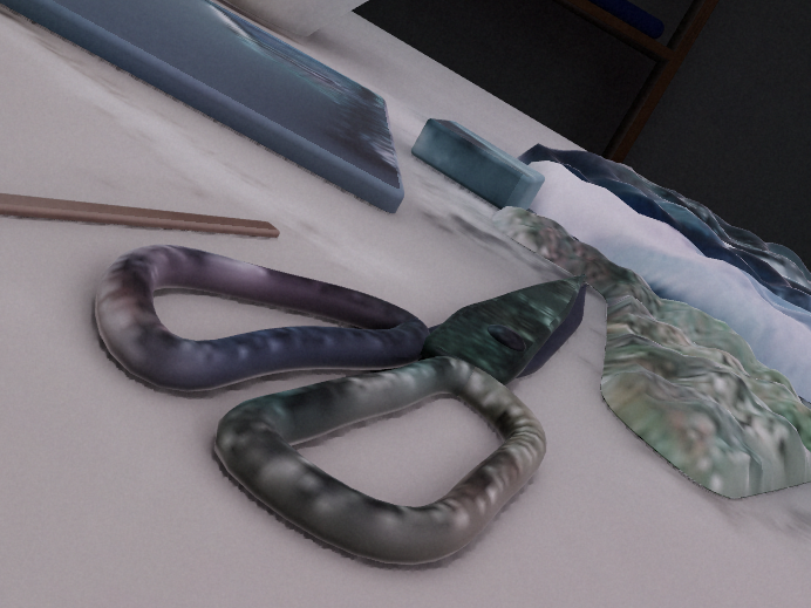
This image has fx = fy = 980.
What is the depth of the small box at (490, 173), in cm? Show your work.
Actual size ≈ 6.8 cm
Edges: (421, 131), (533, 199)
Apparent size = √((533 - 421)² + (199 - 131)²) = 131 px
Depth = focal length × actual size / apparent size = 980 × 6.8 / 131 = 50.9 cm
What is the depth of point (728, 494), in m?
0.275
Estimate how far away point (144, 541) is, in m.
0.132
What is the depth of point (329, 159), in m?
0.358
